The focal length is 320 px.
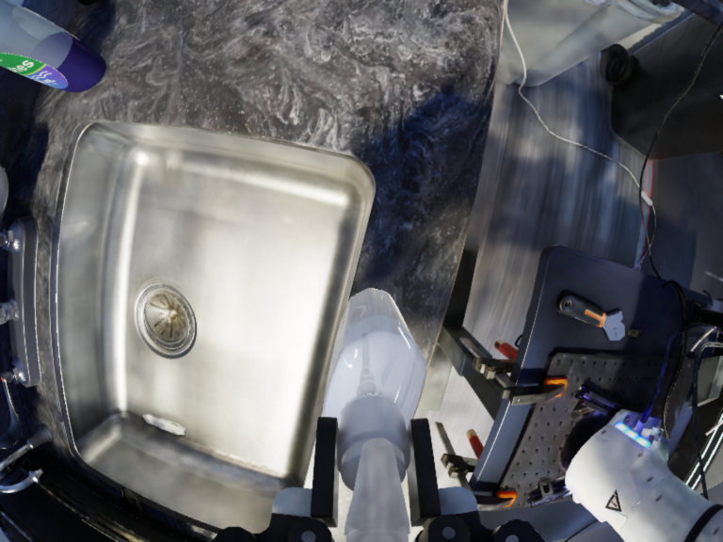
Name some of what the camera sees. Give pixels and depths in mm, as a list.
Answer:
- faucet (19,231): 240 mm
- sink strainer (160,325): 455 mm
- translucent plastic bottle (382,333): 127 mm
- dish soap bottle (88,68): 216 mm

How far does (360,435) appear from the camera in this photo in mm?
94

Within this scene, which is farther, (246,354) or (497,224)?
(497,224)

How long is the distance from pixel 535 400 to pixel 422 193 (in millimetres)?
299

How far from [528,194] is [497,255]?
0.280m

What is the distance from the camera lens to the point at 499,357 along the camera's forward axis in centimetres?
118.9

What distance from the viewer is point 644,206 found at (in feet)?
3.674

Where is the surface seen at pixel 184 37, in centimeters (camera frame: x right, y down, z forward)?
(-19.5, -25.7, 24.9)

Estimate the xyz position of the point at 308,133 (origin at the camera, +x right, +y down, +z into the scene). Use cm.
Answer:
(-4.7, -12.3, 26.6)

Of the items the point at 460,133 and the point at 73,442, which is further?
the point at 73,442

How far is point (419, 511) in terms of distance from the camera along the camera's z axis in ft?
0.241

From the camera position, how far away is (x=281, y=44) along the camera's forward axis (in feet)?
0.834

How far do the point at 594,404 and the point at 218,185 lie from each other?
0.635 metres

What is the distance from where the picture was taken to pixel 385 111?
0.867ft

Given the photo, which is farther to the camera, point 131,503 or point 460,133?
point 131,503

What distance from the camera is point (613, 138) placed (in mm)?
1085

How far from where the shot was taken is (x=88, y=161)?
30.1 cm

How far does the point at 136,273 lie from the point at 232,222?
19.1 cm
